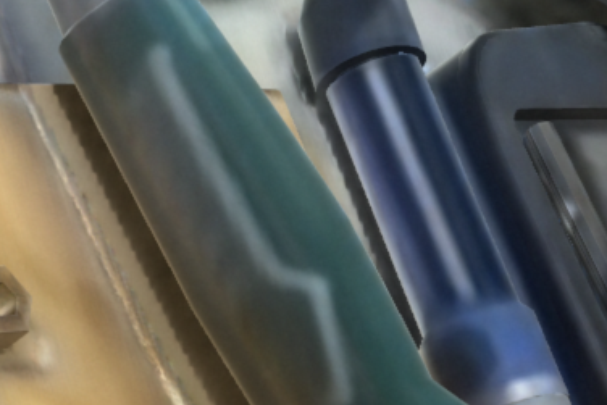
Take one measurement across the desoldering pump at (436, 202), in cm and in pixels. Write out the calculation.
True size ≈ 1.6 cm
Edges: (379, 226), (471, 188)
Apparent size = √((471 − 379)² + (226 − 188)²) = 100 px
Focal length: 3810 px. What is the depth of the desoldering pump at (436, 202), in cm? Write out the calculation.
Distance from the camera = focal length × true size / apparent size = 3810 × 1.6 / 100 = 61.0 cm
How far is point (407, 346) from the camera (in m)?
0.54
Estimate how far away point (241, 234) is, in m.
0.54
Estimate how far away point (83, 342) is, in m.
0.54
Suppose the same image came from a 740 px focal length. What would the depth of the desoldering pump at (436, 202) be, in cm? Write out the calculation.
Distance from the camera = focal length × true size / apparent size = 740 × 1.6 / 100 = 11.8 cm
